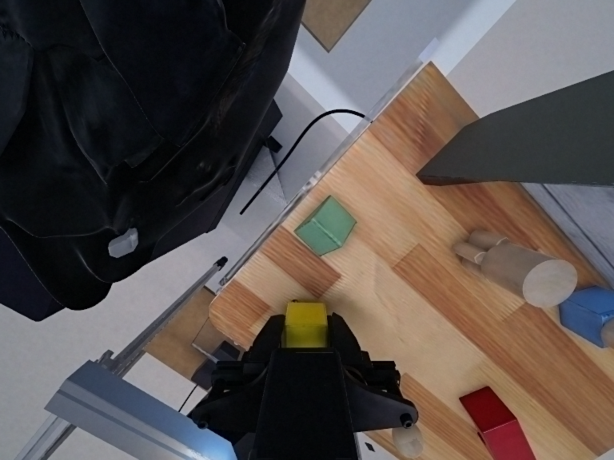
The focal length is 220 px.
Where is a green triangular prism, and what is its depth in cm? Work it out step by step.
Pixel: (332, 222)
Endpoints: (309, 247), (346, 210)
Size in the image = √((346 - 309)² + (247 - 210)²) = 52 px
Real size ≈ 3.9 cm
Distance from the camera = focal length · real size / size in the image = 220 · 3.9 / 52 = 16.5 cm
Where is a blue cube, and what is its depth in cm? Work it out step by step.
Pixel: (583, 316)
Endpoints: (582, 336), (590, 286)
Size in the image = √((590 - 582)² + (336 - 286)²) = 51 px
Real size ≈ 4.0 cm
Distance from the camera = focal length · real size / size in the image = 220 · 4.0 / 51 = 17.3 cm
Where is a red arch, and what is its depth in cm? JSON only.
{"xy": [505, 430], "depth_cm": 17.8}
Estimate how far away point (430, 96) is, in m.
0.149
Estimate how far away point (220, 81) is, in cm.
15.2
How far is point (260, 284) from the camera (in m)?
0.182
